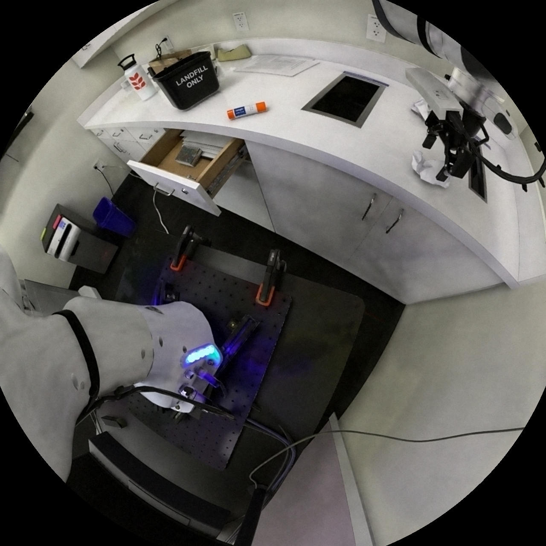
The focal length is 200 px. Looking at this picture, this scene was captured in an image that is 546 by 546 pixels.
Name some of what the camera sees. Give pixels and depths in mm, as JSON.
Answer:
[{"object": "blue waste bin", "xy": [104, 209], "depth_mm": 1230}, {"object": "black landfill bin", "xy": [195, 86], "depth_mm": 420}, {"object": "printed sheet", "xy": [304, 67], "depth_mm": 478}, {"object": "shredder", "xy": [72, 242], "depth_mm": 969}, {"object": "drawer", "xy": [179, 181], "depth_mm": 473}]

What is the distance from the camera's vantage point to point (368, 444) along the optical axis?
1.664 feet

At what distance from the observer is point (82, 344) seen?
10.1 cm

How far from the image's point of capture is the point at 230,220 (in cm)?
134.5

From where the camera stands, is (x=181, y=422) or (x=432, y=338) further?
(x=432, y=338)

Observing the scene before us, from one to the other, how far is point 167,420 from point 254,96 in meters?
0.913

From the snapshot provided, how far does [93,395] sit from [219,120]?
0.627 m

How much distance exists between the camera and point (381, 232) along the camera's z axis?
55.4cm

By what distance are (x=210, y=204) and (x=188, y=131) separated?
16.61 inches

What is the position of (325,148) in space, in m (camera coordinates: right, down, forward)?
(0.113, -0.267, 0.369)

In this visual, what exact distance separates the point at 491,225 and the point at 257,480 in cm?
82.7

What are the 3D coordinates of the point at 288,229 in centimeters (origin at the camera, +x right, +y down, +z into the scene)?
(7.9, -21.6, 99.0)

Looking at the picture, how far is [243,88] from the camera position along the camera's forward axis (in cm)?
47.7

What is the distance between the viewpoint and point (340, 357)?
351 millimetres

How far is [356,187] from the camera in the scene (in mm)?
445

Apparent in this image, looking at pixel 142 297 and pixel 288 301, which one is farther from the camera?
pixel 142 297

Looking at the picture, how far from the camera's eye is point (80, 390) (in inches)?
3.26

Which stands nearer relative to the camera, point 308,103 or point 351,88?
point 308,103
